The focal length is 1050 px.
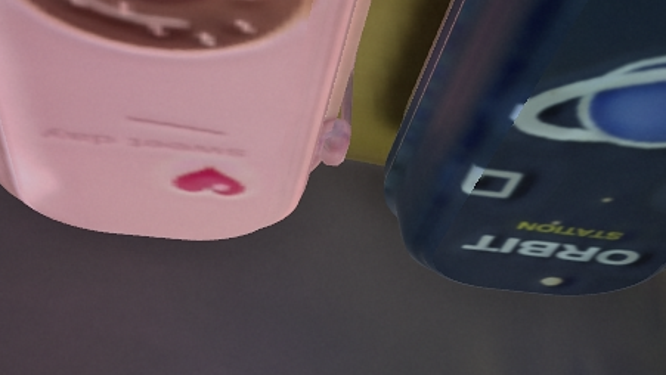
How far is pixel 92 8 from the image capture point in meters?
0.17

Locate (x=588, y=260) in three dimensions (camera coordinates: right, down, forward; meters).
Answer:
(0.060, 0.017, 0.245)

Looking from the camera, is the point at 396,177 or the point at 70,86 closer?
the point at 70,86

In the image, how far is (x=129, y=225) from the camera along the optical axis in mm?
238

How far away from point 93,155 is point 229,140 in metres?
0.03

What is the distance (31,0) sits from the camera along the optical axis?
0.16 m

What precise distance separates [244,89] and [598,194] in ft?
0.26

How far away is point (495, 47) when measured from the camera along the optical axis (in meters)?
0.18

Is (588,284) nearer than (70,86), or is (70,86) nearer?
(70,86)

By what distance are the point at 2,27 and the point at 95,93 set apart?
0.075 feet

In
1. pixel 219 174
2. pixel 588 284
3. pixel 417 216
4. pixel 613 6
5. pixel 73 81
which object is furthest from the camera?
pixel 588 284

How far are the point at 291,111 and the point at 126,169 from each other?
0.140ft

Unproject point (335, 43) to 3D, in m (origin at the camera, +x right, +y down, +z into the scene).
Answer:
(0.001, -0.024, 0.177)

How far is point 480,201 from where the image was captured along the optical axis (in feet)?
0.72

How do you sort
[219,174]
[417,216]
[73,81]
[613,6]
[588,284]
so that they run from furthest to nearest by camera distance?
[588,284] → [417,216] → [219,174] → [73,81] → [613,6]

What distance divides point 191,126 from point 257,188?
0.089ft

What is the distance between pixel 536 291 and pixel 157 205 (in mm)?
98

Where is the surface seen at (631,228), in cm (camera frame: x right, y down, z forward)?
(6.5, 0.9, 22.8)

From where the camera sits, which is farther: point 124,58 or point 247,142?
point 247,142

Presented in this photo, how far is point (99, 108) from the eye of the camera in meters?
0.19

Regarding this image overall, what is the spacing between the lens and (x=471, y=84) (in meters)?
0.19

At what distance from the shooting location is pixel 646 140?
19.4 cm

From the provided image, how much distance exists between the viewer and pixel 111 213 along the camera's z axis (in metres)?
0.23
